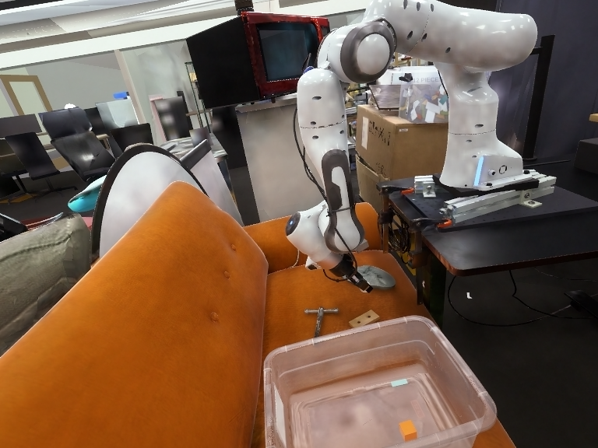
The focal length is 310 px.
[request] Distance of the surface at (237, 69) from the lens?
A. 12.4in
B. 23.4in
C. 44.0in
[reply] C
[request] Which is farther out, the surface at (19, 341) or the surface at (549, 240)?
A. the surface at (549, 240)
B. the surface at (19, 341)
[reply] A
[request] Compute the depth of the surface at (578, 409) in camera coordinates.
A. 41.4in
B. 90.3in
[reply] A
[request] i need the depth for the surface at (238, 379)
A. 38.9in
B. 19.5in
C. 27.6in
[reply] C
